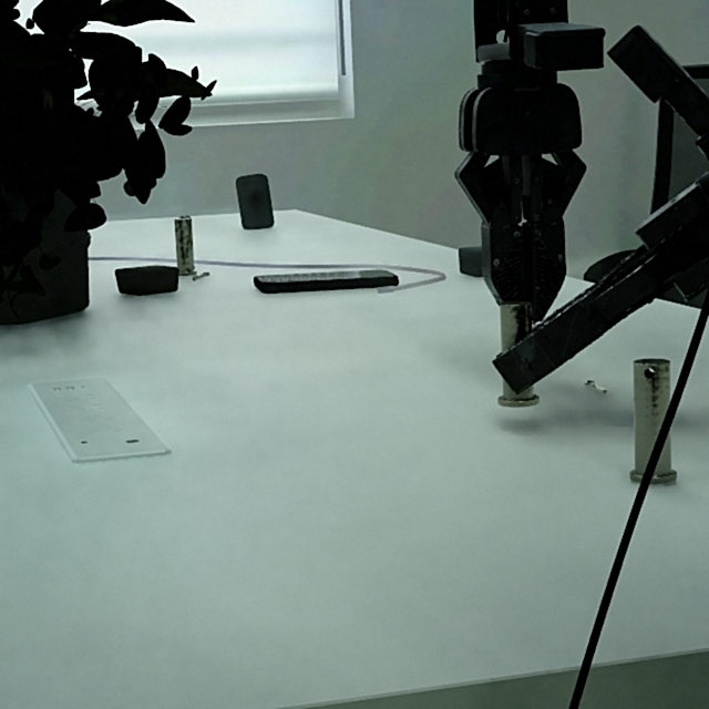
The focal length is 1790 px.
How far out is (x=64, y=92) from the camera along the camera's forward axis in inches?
69.95

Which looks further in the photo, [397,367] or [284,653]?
[397,367]

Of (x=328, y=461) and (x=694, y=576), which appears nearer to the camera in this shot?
(x=694, y=576)

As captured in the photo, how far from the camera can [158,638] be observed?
73.2 cm

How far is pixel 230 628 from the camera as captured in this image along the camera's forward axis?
0.741 m

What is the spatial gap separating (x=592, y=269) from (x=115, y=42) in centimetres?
123.2

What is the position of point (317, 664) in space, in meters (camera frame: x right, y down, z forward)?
(-0.014, 0.120, 0.693)

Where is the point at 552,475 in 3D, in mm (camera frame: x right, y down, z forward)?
(110, 67, 992)

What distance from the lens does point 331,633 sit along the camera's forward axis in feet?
2.396

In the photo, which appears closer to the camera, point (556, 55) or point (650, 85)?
point (650, 85)

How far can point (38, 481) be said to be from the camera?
40.59 inches

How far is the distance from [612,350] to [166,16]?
2.098ft

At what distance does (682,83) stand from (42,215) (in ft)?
2.420

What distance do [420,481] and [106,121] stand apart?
85.1 centimetres

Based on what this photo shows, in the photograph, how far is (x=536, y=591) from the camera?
77.7 cm

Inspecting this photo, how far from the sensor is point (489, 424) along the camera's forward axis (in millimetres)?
1140

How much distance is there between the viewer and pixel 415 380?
1313 mm
